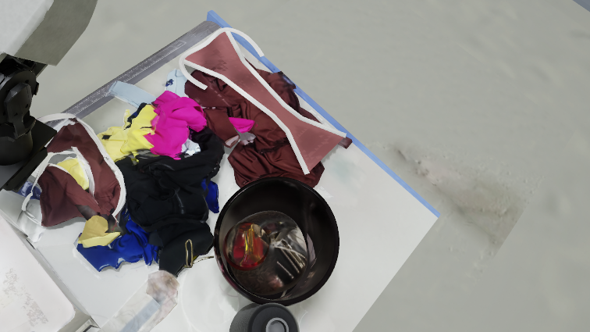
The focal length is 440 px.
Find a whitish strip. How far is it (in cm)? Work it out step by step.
Position in the image: (149, 298)
Edges: (124, 304), (151, 329)
Size in the image = √((151 − 124)² + (329 − 304)²) = 37 px
Real size ≈ 4.9 cm
Distance = focal length × real size / size in the image = 440 × 4.9 / 37 = 58.3 cm
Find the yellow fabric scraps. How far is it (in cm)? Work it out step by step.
Position in the image: (136, 137)
Edges: (106, 150), (159, 116)
Size in the image = √((159 − 106)² + (150 − 116)²) = 63 px
Real size ≈ 9.8 cm
Distance = focal length × real size / size in the image = 440 × 9.8 / 63 = 68.4 cm
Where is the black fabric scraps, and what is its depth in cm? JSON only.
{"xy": [161, 178], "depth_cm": 60.8}
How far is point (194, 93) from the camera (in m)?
0.737
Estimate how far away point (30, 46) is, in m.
0.416
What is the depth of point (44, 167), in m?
0.625
